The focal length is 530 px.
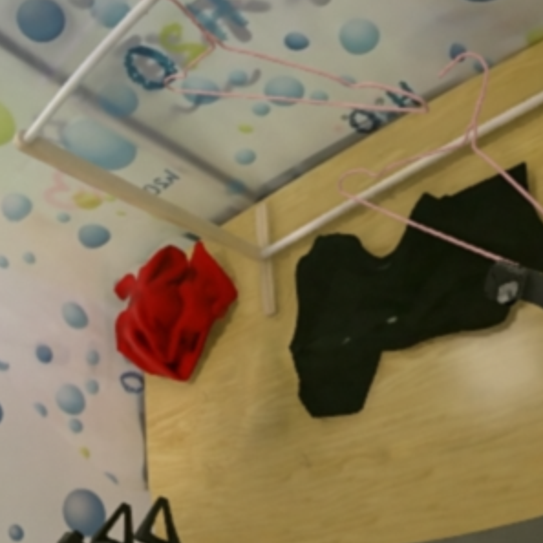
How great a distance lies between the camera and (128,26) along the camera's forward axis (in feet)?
1.58

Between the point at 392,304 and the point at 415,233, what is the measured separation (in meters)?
0.10

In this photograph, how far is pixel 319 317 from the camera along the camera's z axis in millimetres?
744

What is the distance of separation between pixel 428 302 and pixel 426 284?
0.080 feet

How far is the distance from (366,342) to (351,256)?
127mm

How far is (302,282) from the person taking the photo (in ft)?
2.56

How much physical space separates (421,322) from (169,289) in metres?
0.46

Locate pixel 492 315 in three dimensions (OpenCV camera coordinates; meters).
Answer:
(0.252, 0.052, 0.570)

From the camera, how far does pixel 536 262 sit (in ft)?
1.81

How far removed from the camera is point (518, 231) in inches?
22.71

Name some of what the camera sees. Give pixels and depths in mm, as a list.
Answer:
- red shirt (167, 291): 910 mm

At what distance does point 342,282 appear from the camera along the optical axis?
2.407 ft

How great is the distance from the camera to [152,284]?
92.7 cm

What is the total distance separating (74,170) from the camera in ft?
2.11

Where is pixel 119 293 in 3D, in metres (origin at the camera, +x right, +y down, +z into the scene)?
(-0.299, 0.044, 1.018)
